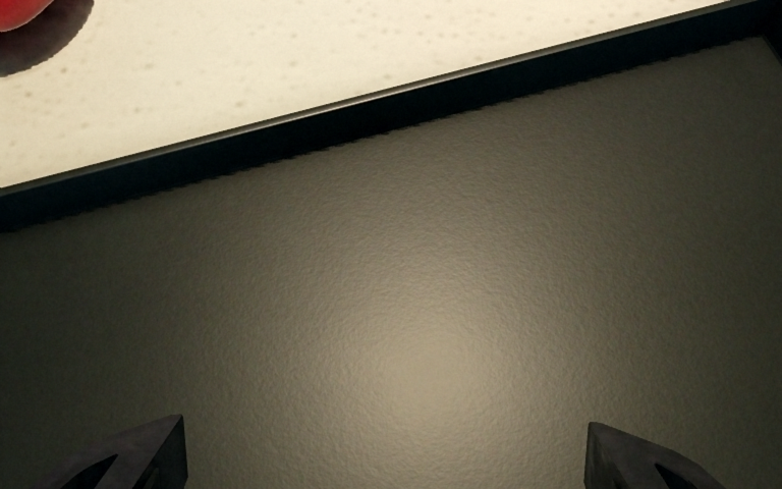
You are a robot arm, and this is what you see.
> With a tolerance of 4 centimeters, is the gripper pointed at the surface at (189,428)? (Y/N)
N
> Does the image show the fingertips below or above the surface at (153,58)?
below
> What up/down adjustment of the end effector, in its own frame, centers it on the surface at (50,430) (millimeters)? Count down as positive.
79
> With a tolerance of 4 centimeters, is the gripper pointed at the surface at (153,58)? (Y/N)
N
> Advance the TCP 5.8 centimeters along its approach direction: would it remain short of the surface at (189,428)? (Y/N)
Y
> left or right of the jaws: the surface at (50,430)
left
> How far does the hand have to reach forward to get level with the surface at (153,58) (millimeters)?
237
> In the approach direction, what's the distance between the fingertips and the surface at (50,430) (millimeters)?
130
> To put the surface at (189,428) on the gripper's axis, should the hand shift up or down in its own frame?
down
